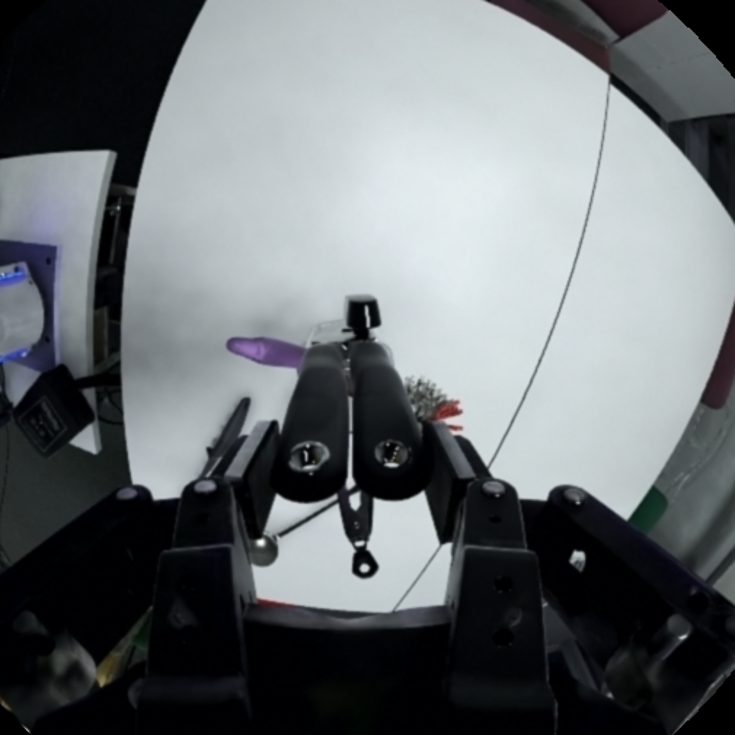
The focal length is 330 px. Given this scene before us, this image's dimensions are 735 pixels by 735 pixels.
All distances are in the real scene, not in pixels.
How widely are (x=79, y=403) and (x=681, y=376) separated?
1.433 metres

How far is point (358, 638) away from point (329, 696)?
0.033ft

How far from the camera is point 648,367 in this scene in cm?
60.5

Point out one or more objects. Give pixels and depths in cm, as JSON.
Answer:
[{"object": "long utensil", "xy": [352, 521], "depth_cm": 29.6}, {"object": "black box", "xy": [47, 414], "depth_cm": 41.5}, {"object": "silver metal ladle", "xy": [267, 550], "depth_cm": 65.4}]

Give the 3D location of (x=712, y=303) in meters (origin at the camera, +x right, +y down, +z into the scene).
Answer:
(0.971, -0.185, 0.562)

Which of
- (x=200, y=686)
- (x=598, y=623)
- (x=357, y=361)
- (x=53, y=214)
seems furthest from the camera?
(x=53, y=214)

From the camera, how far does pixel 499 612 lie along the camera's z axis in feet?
0.105

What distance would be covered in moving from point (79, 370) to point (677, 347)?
135.7 centimetres

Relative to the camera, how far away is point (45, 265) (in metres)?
0.375

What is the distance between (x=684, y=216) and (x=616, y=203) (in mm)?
274

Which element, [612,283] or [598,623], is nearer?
[598,623]

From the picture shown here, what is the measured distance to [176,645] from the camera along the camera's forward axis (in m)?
0.024

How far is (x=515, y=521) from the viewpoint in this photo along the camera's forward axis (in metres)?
0.055

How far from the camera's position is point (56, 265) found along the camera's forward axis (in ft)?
1.249

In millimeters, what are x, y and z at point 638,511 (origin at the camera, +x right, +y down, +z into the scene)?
(1095, 565, 937)

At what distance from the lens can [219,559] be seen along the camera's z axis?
0.039 metres

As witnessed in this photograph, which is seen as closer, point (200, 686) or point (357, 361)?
point (200, 686)

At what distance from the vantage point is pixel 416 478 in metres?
0.091
